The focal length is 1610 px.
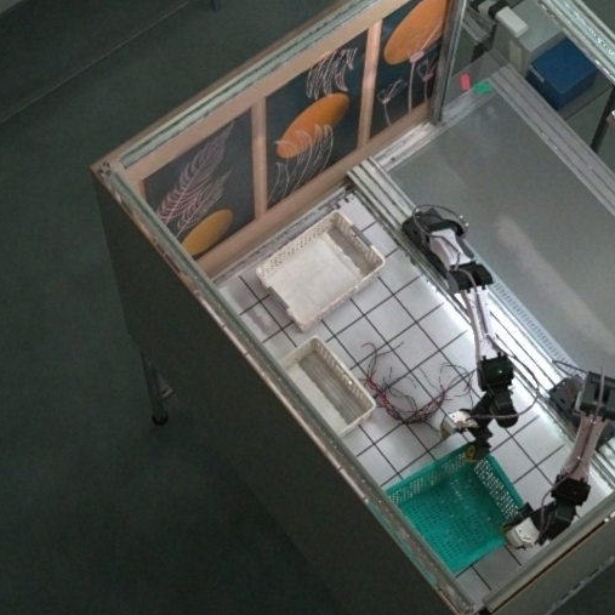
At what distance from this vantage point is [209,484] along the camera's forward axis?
16.200ft

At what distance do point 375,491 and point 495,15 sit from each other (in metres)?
1.832

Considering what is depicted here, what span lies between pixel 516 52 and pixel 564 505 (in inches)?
54.93

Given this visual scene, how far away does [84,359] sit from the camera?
5.082 m

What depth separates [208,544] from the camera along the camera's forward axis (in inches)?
191.67

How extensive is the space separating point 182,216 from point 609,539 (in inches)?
50.77

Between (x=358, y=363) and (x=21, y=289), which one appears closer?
(x=358, y=363)

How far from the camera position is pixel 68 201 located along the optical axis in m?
5.287

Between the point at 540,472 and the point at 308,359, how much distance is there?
673mm

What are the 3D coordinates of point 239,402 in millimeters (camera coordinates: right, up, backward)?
(-152, -212, -3607)

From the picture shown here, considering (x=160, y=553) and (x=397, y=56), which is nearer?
(x=397, y=56)

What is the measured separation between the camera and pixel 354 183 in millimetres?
4475

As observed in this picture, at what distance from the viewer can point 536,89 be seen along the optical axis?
4615 mm

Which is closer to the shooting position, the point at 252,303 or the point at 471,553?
the point at 471,553

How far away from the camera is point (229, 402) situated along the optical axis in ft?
12.159

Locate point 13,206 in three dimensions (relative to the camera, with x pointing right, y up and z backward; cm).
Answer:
(-96.3, 33.0, -527.7)

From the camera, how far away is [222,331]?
3305 mm
